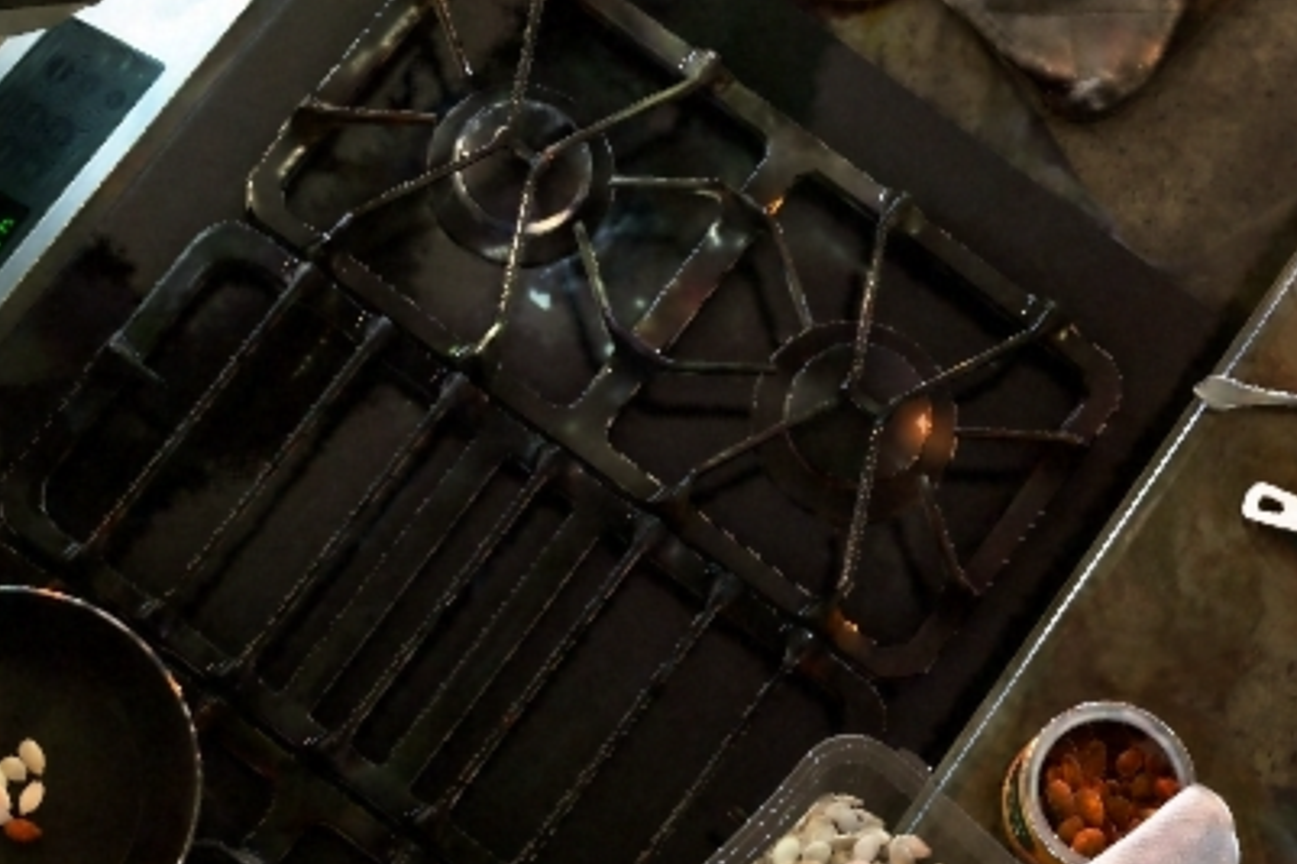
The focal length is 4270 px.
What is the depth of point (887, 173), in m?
2.38
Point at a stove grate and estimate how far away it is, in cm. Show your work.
Position in the image: (250, 694)
Edges: (323, 772), (565, 450)
Apparent size = √((565 − 323)² + (772 − 450)²) = 403 px
Actual size ≈ 21.1 cm
Distance = focal length × actual size / apparent size = 4270 × 21.1 / 403 = 223.6 cm
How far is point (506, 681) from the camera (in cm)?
228.2
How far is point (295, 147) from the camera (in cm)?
232.1
